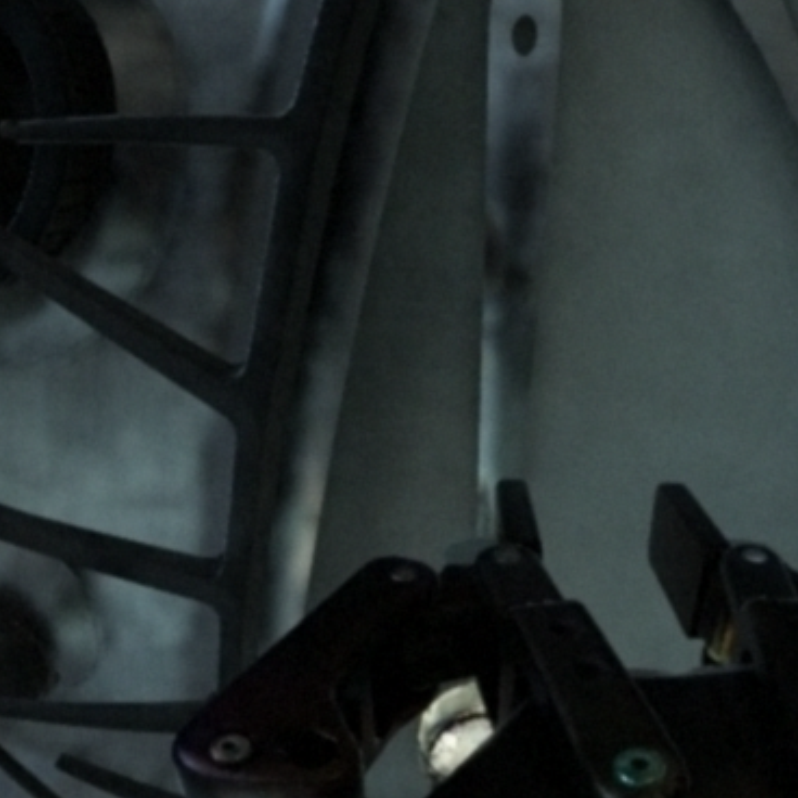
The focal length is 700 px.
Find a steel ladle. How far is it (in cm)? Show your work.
Position in the image: (510, 211)
Opposite edges: (483, 255), (541, 259)
Size in pixels = sqrt((541 - 483)**2 + (259 - 255)**2) = 58 px
True size ~ 1.7 cm
Depth = focal length * true size / size in pixels = 700 * 1.7 / 58 = 20.5 cm
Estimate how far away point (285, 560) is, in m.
0.230
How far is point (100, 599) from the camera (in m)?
0.299
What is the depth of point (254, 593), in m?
0.212
